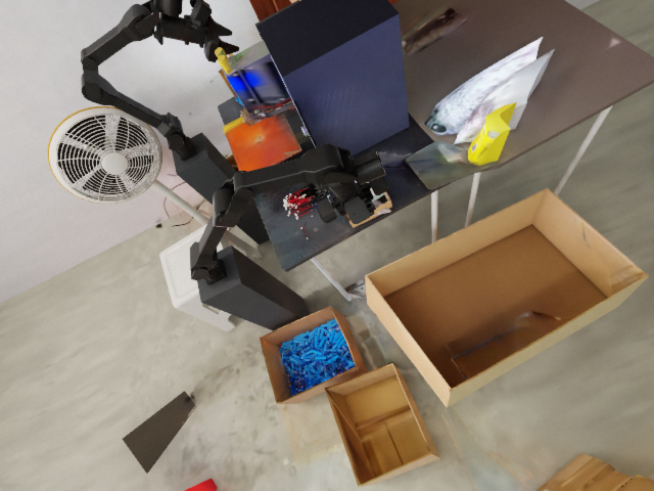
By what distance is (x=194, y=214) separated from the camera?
1933 mm

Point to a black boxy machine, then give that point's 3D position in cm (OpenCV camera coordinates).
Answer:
[302,50], at (-5.6, -45.3, 80.7)

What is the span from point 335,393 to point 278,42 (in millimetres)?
1217

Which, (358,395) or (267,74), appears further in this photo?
(358,395)

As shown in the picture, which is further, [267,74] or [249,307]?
[249,307]

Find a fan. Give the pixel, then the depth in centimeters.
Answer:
[108, 160], 128.1 centimeters

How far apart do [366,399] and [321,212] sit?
0.942m

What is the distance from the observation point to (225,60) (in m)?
0.838

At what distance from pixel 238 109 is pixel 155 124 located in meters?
0.317

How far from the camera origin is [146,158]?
138.6 cm

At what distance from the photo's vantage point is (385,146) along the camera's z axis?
1.092m

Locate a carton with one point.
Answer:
(577, 480)

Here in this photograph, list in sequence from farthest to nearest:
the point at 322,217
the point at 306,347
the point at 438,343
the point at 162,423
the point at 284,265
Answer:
the point at 162,423 → the point at 306,347 → the point at 438,343 → the point at 284,265 → the point at 322,217

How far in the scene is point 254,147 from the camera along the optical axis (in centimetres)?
109.0

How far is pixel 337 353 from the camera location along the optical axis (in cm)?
147.7

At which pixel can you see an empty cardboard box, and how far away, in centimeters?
[389,445], 136.6 centimeters

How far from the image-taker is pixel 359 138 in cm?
105.0

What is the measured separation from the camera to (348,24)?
0.798 meters

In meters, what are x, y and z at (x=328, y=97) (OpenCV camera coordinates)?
(0.004, -0.376, 0.884)

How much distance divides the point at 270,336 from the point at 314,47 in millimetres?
1084

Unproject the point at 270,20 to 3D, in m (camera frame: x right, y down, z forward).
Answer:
(-0.145, -0.573, 0.887)
